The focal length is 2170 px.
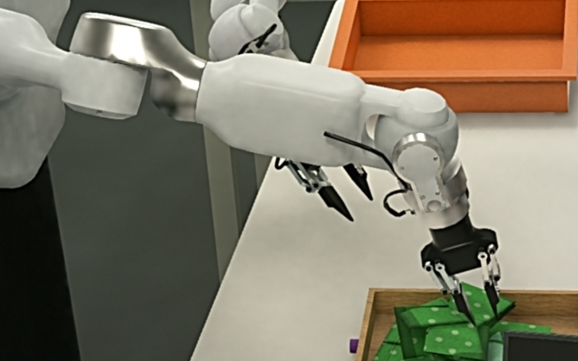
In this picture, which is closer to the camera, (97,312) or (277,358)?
(277,358)

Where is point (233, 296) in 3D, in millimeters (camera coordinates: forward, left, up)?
(2897, 74, -155)

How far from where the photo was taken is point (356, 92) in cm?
241.8

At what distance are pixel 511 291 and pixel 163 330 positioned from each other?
1.520m

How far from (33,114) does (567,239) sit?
2.443ft

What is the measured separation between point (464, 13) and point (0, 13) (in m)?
1.127

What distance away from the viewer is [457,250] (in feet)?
8.339

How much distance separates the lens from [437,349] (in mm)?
2617

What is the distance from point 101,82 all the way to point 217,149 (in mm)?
1555

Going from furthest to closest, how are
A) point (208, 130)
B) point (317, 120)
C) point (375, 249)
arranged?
1. point (208, 130)
2. point (375, 249)
3. point (317, 120)

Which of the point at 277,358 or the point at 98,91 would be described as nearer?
the point at 98,91

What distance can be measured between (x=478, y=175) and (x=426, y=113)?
0.738 metres

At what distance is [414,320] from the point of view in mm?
2655

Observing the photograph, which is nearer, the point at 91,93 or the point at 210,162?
the point at 91,93

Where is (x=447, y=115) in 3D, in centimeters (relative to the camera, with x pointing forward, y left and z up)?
(242.0, -17.6, 7.2)

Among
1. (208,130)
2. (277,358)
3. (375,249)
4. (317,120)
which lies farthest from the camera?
(208,130)

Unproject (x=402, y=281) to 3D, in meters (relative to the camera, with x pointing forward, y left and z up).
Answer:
(2.899, -0.152, -0.134)

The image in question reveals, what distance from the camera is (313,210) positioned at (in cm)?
307.8

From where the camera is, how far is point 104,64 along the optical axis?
243.0 centimetres

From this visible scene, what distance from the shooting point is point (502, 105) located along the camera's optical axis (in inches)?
129.15

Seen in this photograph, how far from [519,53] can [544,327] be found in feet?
2.632

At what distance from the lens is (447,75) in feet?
10.686

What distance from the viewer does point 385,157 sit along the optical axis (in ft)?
7.897
